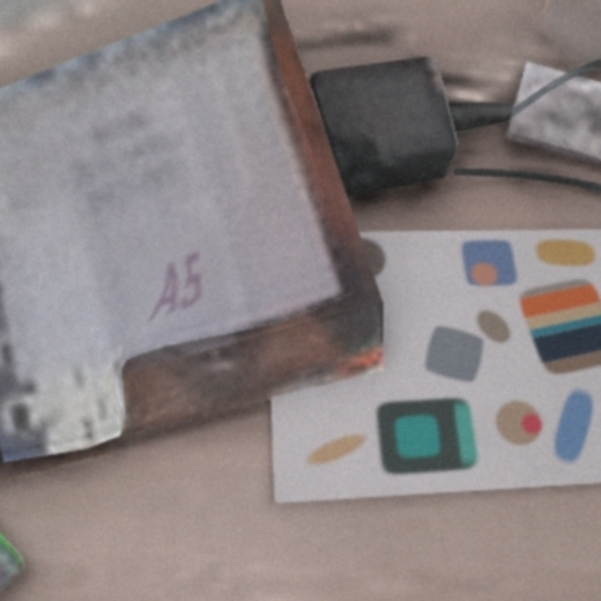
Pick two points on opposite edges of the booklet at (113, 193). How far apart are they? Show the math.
Physical size ≈ 20.0 cm
Edges: (72, 60), (185, 420)
Size in the image = √((185 - 72)² + (420 - 60)²) = 377 px
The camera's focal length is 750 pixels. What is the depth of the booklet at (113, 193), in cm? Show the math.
Depth = focal length × physical size / size in the image = 750 × 20.0 / 377 = 39.8 cm
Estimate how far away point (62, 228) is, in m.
0.377
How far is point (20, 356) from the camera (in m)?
0.362
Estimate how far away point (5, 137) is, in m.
0.390
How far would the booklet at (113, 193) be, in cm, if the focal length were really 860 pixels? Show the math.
Depth = focal length × physical size / size in the image = 860 × 20.0 / 377 = 45.6 cm
